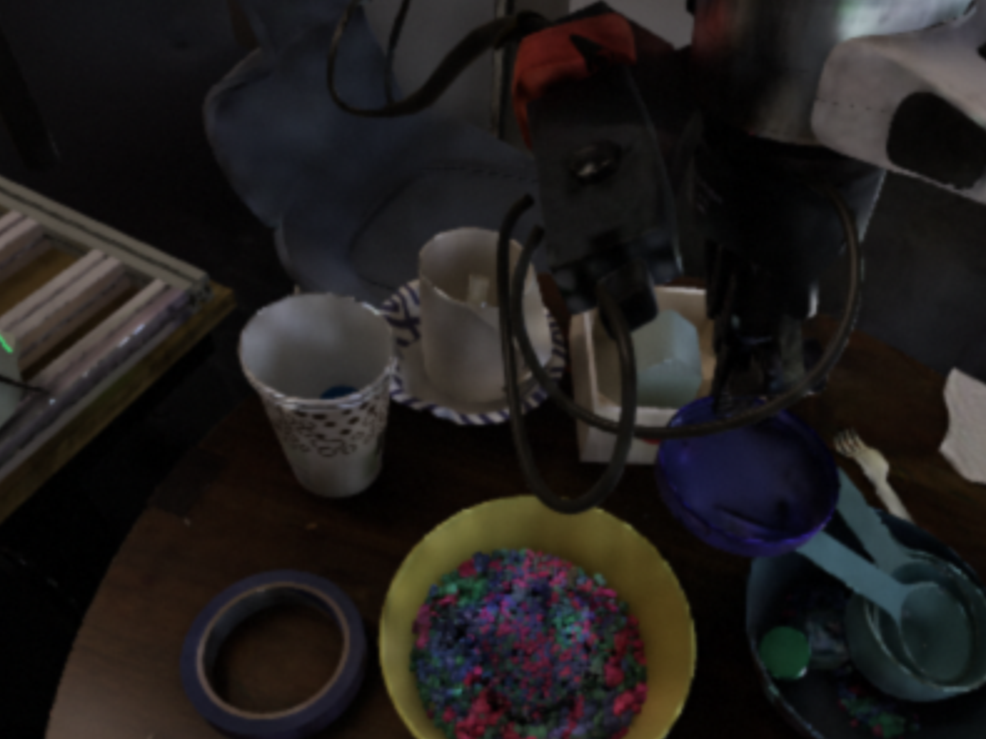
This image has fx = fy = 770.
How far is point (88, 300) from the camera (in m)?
0.87
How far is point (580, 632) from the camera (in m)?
0.47
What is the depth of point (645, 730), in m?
0.42
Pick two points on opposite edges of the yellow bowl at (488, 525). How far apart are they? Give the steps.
Real size ~ 17.5 cm
Opposite edges: (382, 615), (691, 677)
Apparent size = sqrt((691 - 382)**2 + (677 - 615)**2) = 315 px
